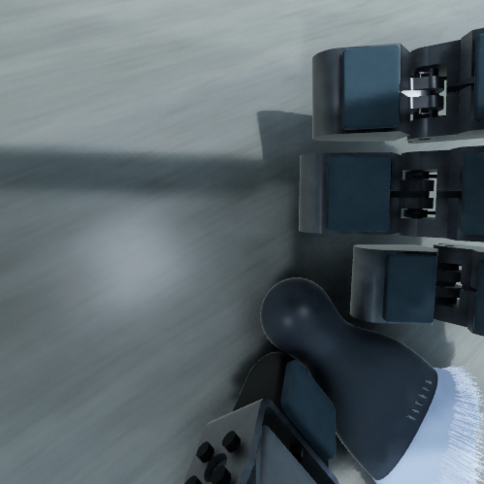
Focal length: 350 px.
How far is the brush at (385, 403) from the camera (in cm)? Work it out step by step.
Actual span ≈ 4.3 cm
Opposite edges: (339, 438), (437, 367)
Span in the image = √((437 − 339)² + (438 − 367)²) = 121 px
Distance from the camera = focal length × actual span ÷ span in the image = 350 × 4.3 ÷ 121 = 12.4 cm
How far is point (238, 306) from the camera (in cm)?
12.0
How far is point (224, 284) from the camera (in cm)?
12.0
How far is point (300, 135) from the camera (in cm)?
14.4
